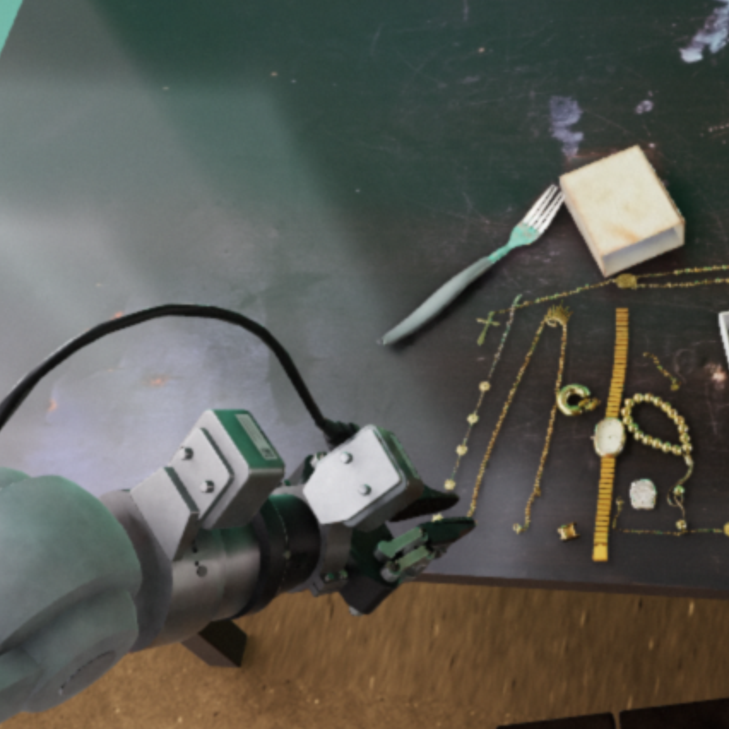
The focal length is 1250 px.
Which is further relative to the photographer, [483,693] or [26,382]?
[483,693]

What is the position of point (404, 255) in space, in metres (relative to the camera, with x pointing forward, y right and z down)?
(1.022, 0.034, -0.089)

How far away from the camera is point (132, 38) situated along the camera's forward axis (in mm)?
1229

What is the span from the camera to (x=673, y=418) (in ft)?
2.918

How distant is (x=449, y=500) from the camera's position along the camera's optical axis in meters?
0.776

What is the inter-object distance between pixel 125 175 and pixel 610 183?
0.438 m

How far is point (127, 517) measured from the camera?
59.8 centimetres

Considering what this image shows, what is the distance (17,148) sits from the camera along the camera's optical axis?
3.909 feet

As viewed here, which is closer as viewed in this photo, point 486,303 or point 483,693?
point 486,303

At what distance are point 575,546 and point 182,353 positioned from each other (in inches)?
14.26

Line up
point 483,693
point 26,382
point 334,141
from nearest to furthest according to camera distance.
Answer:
point 26,382, point 334,141, point 483,693

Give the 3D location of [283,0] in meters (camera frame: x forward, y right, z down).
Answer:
(1.206, -0.075, -0.347)

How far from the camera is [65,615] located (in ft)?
1.732

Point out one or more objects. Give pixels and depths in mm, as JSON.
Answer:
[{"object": "grey handled fork", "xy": [423, 314], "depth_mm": 980}, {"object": "cream box sleeve", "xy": [625, 214], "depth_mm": 951}]

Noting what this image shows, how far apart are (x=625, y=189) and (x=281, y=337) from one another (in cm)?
29.7

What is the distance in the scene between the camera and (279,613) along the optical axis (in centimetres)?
164.0

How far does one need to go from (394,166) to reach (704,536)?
42.3 cm

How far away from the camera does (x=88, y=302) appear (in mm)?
1080
